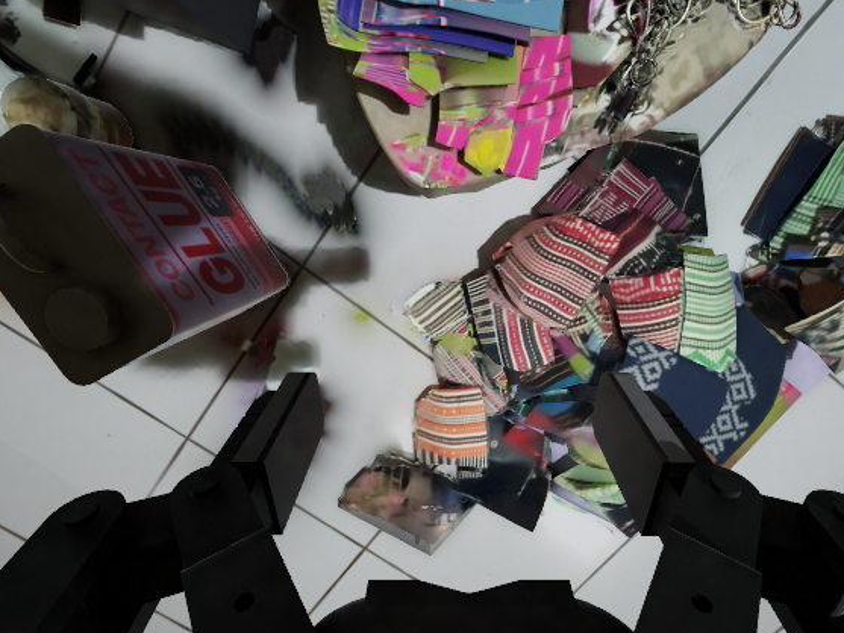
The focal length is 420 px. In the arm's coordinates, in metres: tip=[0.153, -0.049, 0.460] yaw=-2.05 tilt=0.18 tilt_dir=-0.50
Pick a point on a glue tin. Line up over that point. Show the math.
Glue tin: at (41, 246)
Where the gripper would land: (448, 251)
Error right in the picture ~ -0.294 m
Error up in the picture ~ 0.025 m
Picture right, in the arm's axes = (cos(yaw), sin(yaw)) = (cos(-2.05), sin(-2.05)) = (-0.461, -0.887)
Picture up, in the arm's axes = (-sin(yaw), cos(yaw)) = (0.887, -0.461)
Move = error right * picture right + error up * picture up = -0.294 * (-0.461, -0.887) + 0.025 * (0.887, -0.461) = (0.158, 0.249) m
New position = tip + move = (0.153, -0.049) + (0.158, 0.249) = (0.311, 0.200) m
Distance to move = sqrt(0.158**2 + 0.249**2) = 0.295 m
Lined up before moving (within 0.02 m)? 0.295 >= 0.02, so no
